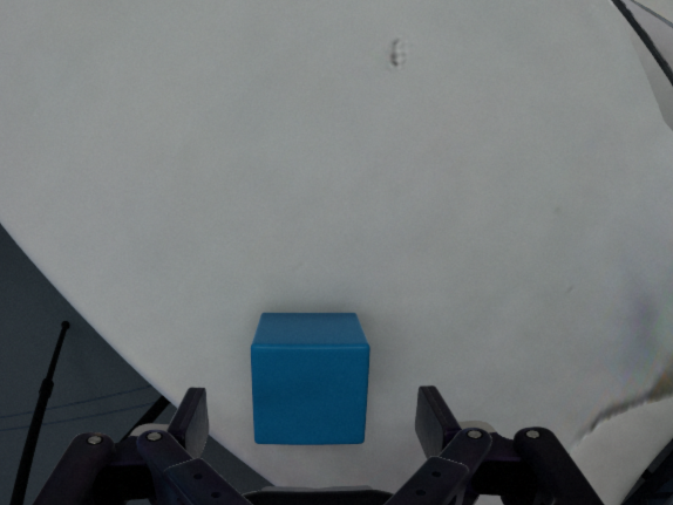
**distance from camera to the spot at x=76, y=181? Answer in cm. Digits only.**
20.4

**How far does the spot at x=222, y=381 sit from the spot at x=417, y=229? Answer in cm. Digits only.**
13.4

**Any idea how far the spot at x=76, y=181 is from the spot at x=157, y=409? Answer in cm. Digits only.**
57.0

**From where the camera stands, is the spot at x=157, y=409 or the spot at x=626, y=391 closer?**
spot at x=626, y=391

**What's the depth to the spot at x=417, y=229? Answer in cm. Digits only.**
22.2

